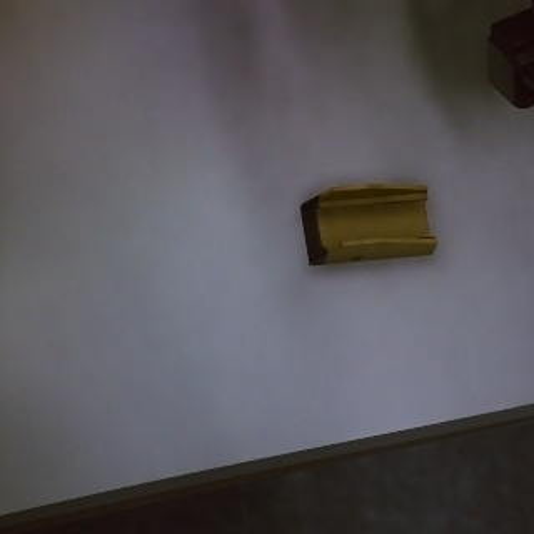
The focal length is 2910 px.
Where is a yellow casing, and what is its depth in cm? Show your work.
Location: (359, 212)
Endpoints: (303, 228), (427, 217)
Size in the image = √((427 − 303)² + (228 − 217)²) = 124 px
Physical size ≈ 6.3 cm
Distance from the camera = focal length × physical size ÷ size in the image = 2910 × 6.3 ÷ 124 = 147.8 cm
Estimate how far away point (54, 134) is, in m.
1.458
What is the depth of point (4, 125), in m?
1.455
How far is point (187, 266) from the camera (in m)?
1.443
